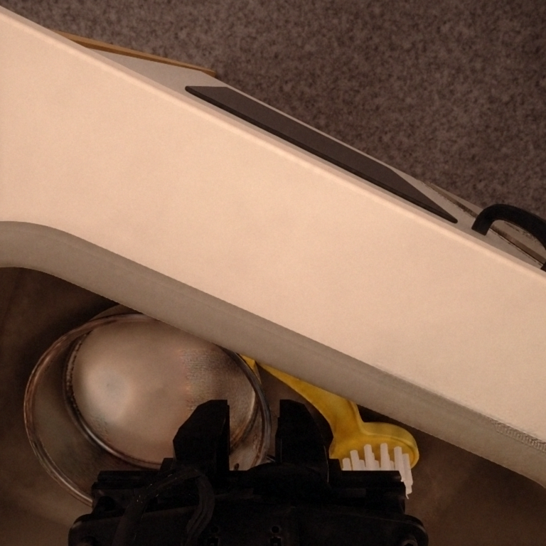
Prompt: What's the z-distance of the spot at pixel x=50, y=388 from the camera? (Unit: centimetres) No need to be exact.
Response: 22 cm

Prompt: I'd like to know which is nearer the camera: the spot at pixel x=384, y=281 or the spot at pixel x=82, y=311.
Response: the spot at pixel x=384, y=281

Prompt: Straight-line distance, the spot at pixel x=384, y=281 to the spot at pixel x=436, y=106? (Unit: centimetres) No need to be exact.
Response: 67 cm

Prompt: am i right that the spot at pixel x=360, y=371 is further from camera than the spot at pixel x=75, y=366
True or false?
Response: false

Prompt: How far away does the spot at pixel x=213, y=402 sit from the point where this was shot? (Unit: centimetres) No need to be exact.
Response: 20 cm

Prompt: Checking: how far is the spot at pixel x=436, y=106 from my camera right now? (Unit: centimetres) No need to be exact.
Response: 74 cm

